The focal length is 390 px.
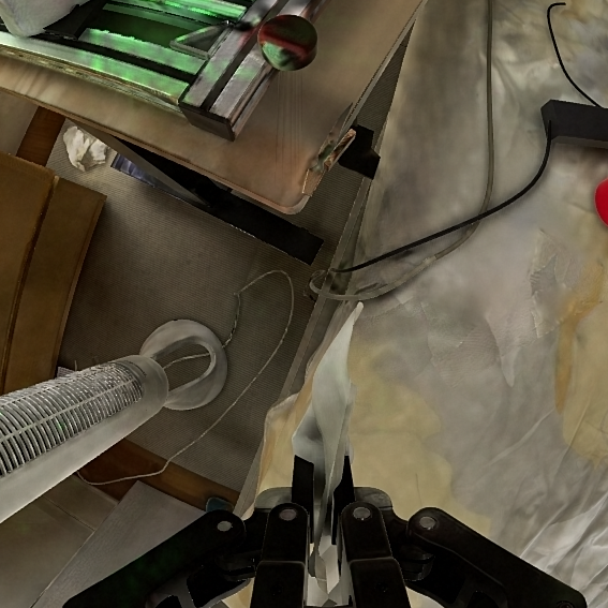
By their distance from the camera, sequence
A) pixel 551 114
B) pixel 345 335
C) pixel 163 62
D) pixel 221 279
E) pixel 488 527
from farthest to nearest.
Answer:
pixel 221 279
pixel 488 527
pixel 551 114
pixel 163 62
pixel 345 335

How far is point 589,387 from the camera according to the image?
0.36m

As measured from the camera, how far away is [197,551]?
0.09 metres

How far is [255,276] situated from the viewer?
41.28 inches

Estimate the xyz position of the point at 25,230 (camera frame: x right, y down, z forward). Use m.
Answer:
(-0.459, -0.122, 0.529)

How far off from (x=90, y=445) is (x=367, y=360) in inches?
15.64

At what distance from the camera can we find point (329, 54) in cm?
26.8

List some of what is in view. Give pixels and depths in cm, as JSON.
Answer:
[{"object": "crumpled white tissues", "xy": [74, 141], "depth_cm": 104.3}]

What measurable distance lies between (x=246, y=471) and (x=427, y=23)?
112.6cm

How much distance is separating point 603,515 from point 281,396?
0.53 meters

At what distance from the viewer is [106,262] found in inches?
42.02

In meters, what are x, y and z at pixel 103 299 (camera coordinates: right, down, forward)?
(-0.597, -0.013, 1.071)

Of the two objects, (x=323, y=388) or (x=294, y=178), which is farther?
(x=294, y=178)

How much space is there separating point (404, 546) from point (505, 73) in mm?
472

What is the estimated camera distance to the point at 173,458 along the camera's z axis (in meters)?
1.07

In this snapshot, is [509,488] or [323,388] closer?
[323,388]

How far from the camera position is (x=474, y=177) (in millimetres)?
365

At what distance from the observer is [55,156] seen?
1.07m
